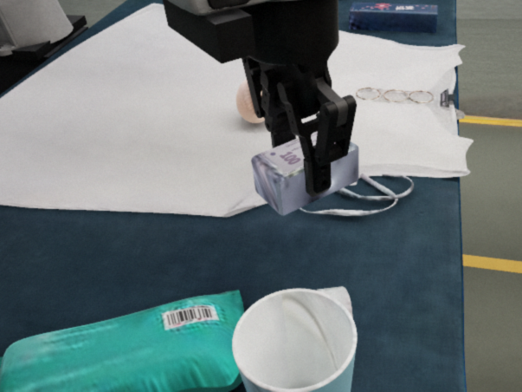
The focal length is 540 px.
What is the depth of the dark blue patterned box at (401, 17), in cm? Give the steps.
Actual span: about 15.7 cm
Edge pixels: (348, 15), (437, 19)
Span in the image = sqrt((437 - 348)^2 + (19 - 15)^2) = 89 px
Depth = focal length * actual span / span in the image = 540 * 15.7 / 89 = 95.3 cm
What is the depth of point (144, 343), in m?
0.41
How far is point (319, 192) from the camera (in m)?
0.46
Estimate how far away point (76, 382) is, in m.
0.39
